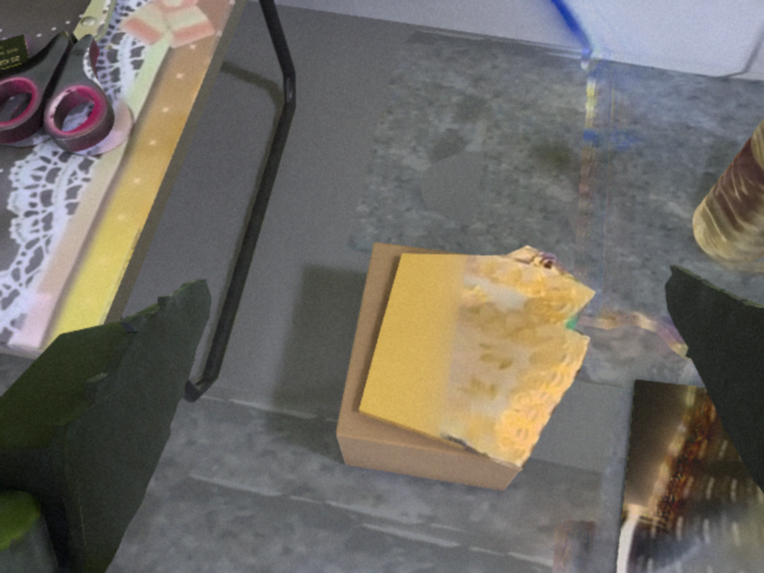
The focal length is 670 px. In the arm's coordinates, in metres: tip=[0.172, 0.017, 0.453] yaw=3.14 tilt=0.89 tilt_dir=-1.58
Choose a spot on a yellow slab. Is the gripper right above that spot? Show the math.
Yellow slab: pixel (492, 389)
Going straight down, the gripper lands at: (408, 521)
Offset right in the image ≈ 0.050 m
Offset up in the image ≈ 0.063 m
Image right, in the arm's axes = (cos(yaw), sin(yaw)) = (cos(3.14), sin(3.14)) = (-1.000, 0.002)
Image up, in the arm's axes = (-sin(yaw), cos(yaw)) = (-0.002, -1.000)
Move = offset right × image right + offset up × image up = 0.050 × (-1.000, 0.002) + 0.063 × (-0.002, -1.000) = (-0.050, -0.063) m
Goal = tip + move = (0.172, 0.017) + (-0.050, -0.063) = (0.122, -0.046) m
Distance to move = √((-0.050)² + (-0.063)²) = 0.080 m
Lined up (within 0.02 m)? 0.080 ≥ 0.02, so no
